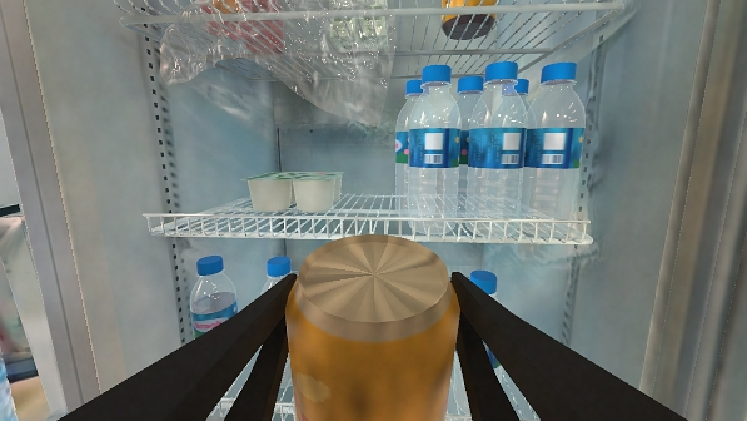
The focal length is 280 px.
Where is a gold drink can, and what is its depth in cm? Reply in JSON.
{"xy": [386, 399], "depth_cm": 7.7}
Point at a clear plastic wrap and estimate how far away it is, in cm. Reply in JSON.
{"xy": [268, 14], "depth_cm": 21.5}
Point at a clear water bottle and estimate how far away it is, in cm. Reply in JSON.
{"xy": [494, 145], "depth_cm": 26.7}
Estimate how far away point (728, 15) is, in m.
0.18
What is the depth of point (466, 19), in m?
0.30
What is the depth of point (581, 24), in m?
0.33
